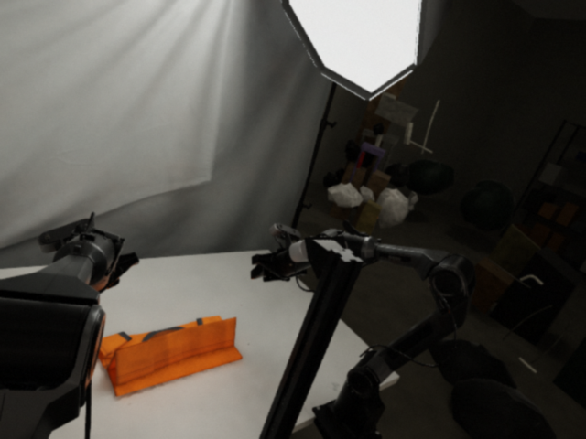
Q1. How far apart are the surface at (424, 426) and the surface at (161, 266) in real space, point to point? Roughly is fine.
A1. The actual distance between the surface at (424, 426) and the surface at (161, 266) is close to 159 centimeters.

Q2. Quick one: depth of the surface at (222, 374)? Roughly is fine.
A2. From where the picture was taken, the surface at (222, 374) is about 89 centimeters away.

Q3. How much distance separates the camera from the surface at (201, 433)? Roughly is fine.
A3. Judging by eye, the surface at (201, 433) is 74 centimeters from the camera.

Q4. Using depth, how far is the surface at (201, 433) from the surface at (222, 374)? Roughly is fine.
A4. The surface at (222, 374) lies at a distance from the surface at (201, 433) of about 16 centimeters.

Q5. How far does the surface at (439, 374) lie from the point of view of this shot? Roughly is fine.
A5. The camera depth at the surface at (439, 374) is 236 centimeters.

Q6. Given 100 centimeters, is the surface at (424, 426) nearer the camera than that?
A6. No

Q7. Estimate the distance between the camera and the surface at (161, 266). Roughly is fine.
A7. The surface at (161, 266) lies at roughly 122 centimeters from the camera.

